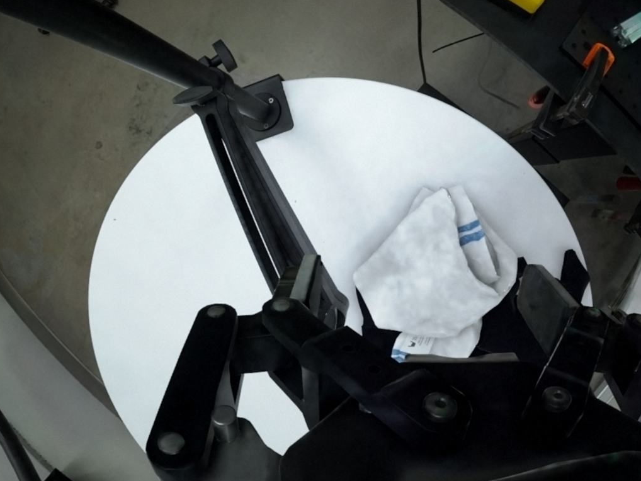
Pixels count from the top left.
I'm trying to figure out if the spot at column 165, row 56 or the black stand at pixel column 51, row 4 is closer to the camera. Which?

In this photo, of the spot at column 165, row 56 and the black stand at pixel column 51, row 4, the one closer to the camera is the black stand at pixel column 51, row 4.

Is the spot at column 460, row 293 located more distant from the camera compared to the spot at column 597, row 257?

No

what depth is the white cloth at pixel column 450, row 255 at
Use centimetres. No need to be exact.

The depth of the white cloth at pixel column 450, row 255 is 46 cm.

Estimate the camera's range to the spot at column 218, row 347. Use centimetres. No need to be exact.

By my estimate, the spot at column 218, row 347 is 9 cm from the camera.

